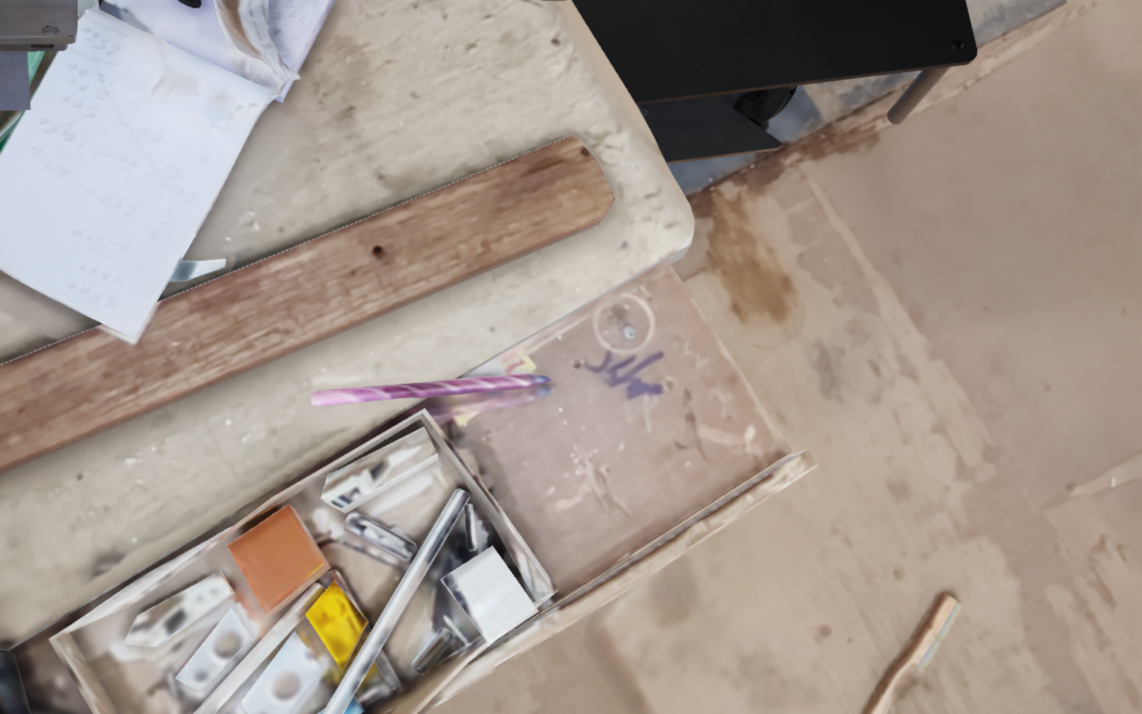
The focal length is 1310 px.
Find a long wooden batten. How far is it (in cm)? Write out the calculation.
Location: (223, 327)
Edge pixels: (274, 255), (311, 345)
Apparent size = √((311 − 274)² + (345 − 255)²) = 97 px
Real size ≈ 5.0 cm
Depth = focal length × real size / apparent size = 1310 × 5.0 / 97 = 67.5 cm
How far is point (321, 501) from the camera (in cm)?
66.3
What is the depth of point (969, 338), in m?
1.560
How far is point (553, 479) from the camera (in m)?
0.678
